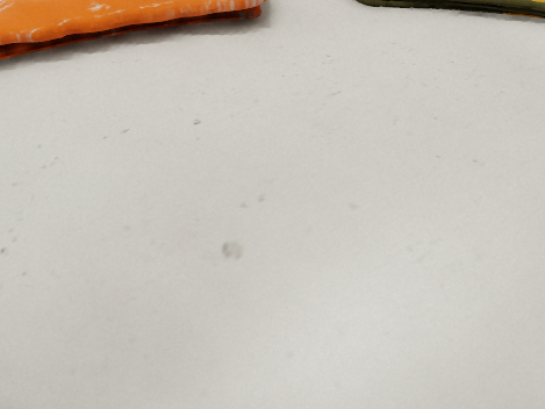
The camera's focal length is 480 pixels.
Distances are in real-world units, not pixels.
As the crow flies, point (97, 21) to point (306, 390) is 27.0 cm.
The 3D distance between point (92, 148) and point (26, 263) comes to 7.0 cm.
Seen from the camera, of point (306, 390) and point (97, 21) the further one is point (97, 21).
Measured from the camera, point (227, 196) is 18.1 cm away.
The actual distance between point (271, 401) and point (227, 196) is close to 8.4 cm.
